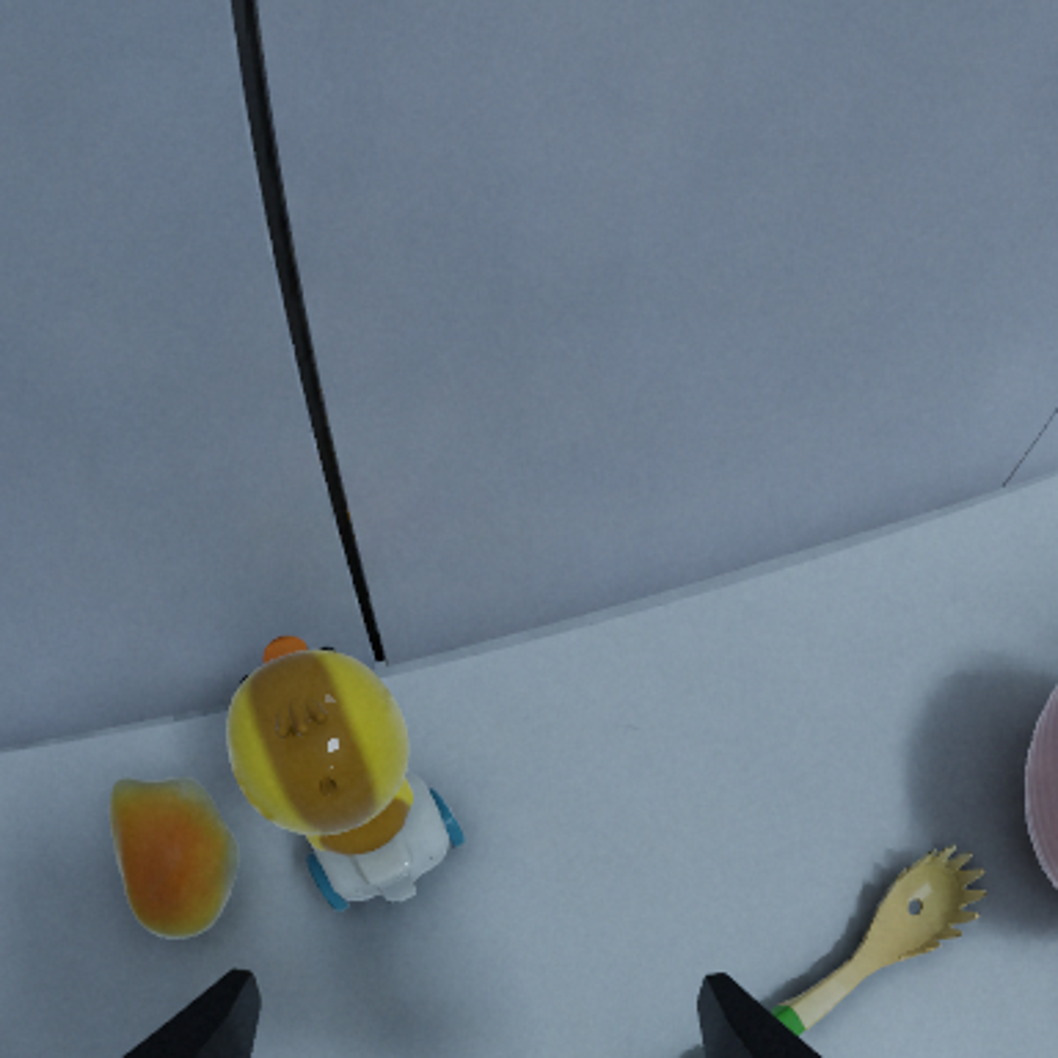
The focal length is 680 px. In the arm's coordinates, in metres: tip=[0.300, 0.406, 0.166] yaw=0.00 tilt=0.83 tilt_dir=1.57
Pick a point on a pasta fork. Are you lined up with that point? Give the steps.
Pasta fork: pixel (943, 910)
Where the gripper would land, going straight down: (482, 987)
Error right in the image ≈ 0.194 m
Error up in the image ≈ 0.007 m
Image right, in the arm's axes = (cos(yaw), sin(yaw)) = (cos(0.00), sin(0.00)) = (1.000, 0.000)
Image up, in the arm's axes = (-sin(yaw), cos(yaw)) = (0.000, 1.000)
Move = error right × image right + error up × image up = 0.194 × (1.000, 0.000) + 0.007 × (0.000, 1.000) = (0.194, 0.007) m
Target = tip + move = (0.300, 0.406) + (0.194, 0.007) = (0.494, 0.413) m
Length of the move = √(0.194² + 0.007²) = 0.194 m
Lined up (within 0.02 m)? 0.194 ≥ 0.02, so no
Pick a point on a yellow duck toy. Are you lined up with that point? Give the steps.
Yellow duck toy: pixel (293, 720)
Where the gripper would land, going straight down: (482, 987)
Error right in the image ≈ -0.045 m
Error up in the image ≈ 0.064 m
Image right, in the arm's axes = (cos(yaw), sin(yaw)) = (cos(0.00), sin(0.00)) = (1.000, 0.000)
Image up, in the arm's axes = (-sin(yaw), cos(yaw)) = (0.000, 1.000)
Move = error right × image right + error up × image up = -0.045 × (1.000, 0.000) + 0.064 × (0.000, 1.000) = (-0.045, 0.064) m
Target = tip + move = (0.300, 0.406) + (-0.045, 0.064) = (0.255, 0.470) m
Length of the move = √((-0.045)² + 0.064²) = 0.078 m
Lined up (within 0.02 m)? 0.078 ≥ 0.02, so no
